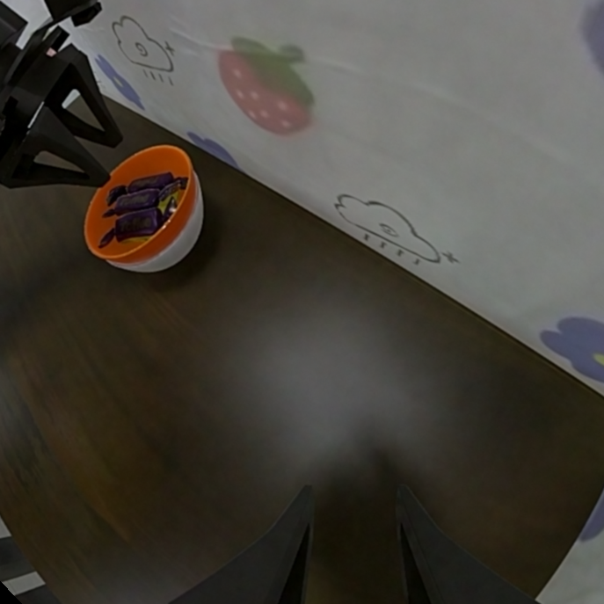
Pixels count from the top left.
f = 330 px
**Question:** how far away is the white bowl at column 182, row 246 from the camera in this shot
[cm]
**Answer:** 26.6cm

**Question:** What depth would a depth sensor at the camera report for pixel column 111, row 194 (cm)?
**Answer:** 26.8cm

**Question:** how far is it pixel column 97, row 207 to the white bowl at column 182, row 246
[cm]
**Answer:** 10.6cm

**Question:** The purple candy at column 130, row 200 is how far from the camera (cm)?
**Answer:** 25.7cm

